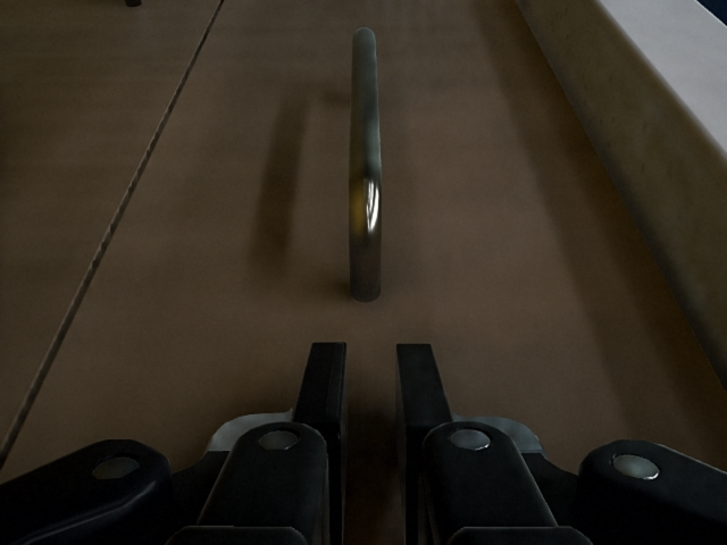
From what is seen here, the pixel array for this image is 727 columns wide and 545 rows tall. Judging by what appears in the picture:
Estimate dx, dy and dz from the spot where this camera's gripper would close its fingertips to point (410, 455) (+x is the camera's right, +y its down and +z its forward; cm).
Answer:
(0.5, 0.1, -3.8)

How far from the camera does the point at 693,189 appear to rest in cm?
14.7

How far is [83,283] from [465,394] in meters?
0.10

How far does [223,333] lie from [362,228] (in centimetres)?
4.3

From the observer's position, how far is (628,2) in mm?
208

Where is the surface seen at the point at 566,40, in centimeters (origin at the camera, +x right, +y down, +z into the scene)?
(8.5, -9.7, 23.8)

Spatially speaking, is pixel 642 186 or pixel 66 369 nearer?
pixel 66 369

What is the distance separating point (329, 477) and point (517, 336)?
0.241 ft

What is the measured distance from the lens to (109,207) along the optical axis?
0.18 m

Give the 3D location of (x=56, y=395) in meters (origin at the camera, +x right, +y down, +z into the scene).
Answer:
(-0.068, 0.027, 0.127)

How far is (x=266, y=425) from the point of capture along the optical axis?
0.07 m

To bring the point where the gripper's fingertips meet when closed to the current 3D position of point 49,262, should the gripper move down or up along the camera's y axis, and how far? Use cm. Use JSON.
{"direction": "up", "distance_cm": 2.7}

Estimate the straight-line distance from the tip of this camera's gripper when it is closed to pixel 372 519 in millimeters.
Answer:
24

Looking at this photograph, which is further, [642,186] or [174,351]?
[642,186]

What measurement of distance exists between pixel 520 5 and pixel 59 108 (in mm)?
233

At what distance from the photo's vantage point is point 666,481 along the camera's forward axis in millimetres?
63

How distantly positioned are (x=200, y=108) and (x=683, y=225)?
0.558ft

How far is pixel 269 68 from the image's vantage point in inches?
9.60

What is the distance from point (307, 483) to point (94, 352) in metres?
0.09

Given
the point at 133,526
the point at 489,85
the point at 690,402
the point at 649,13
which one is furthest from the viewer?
the point at 489,85

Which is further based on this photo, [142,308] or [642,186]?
[642,186]

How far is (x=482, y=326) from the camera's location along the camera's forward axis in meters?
0.14

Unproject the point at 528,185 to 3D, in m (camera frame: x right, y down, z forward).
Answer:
(0.053, -0.028, 0.183)

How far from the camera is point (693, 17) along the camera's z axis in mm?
197

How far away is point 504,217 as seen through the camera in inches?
6.75

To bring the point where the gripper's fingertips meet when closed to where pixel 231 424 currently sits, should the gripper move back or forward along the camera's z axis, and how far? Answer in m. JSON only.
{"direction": "back", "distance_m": 0.031}

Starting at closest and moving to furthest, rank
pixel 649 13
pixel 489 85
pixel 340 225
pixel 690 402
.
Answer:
pixel 690 402 < pixel 340 225 < pixel 649 13 < pixel 489 85
